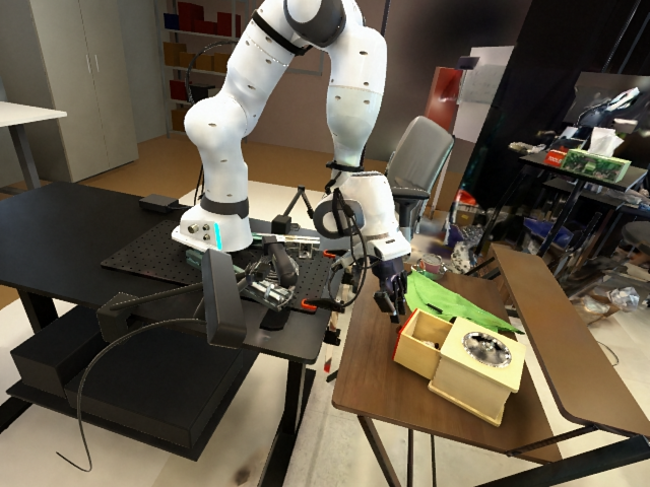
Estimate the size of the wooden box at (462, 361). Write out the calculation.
Actual span: about 27.2 cm
Edges: (396, 328), (517, 389)
Span in the image = sqrt((517 - 396)^2 + (389 - 328)^2) = 136 px
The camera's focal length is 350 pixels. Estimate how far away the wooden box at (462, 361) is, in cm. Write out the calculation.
Distance = focal length * actual span / span in the image = 350 * 27.2 / 136 = 70.0 cm
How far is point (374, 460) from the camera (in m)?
1.317
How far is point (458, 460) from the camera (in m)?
1.346
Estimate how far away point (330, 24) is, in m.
0.607
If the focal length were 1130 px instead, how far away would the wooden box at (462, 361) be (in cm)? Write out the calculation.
Distance = focal length * actual span / span in the image = 1130 * 27.2 / 136 = 226.0 cm
